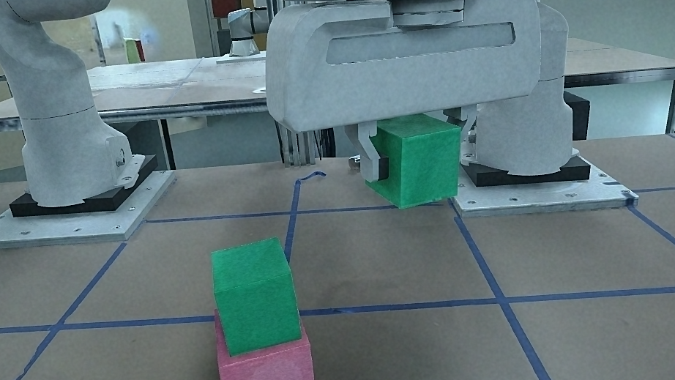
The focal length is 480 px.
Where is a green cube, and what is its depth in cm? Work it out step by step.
Pixel: (265, 275)
Edge pixels: (243, 245), (268, 346)
Span in the image = sqrt((268 - 243)^2 + (346 - 245)^2) = 104 px
Physical span ≈ 6.8 cm
Distance = focal length * physical span / span in the image = 480 * 6.8 / 104 = 31.4 cm
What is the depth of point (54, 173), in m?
0.755
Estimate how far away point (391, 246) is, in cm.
63.5
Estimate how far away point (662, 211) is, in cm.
66.3
